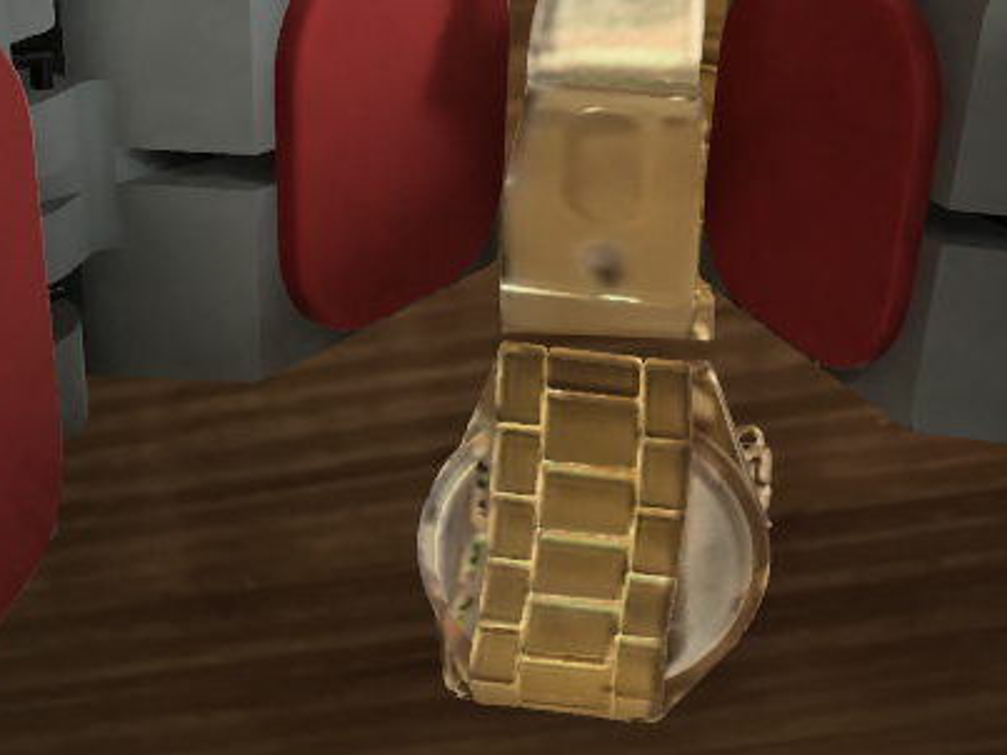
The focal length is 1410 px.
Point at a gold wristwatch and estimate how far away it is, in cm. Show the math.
Location: (538, 561)
Opposite edges: (422, 516), (769, 551)
Apparent span = √((769 − 422)² + (551 − 516)²) = 349 px
True span ≈ 4.1 cm
Distance = focal length × true span ÷ apparent span = 1410 × 4.1 ÷ 349 = 16.6 cm
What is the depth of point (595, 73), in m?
0.11
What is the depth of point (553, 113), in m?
0.12
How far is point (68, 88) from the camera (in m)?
0.10
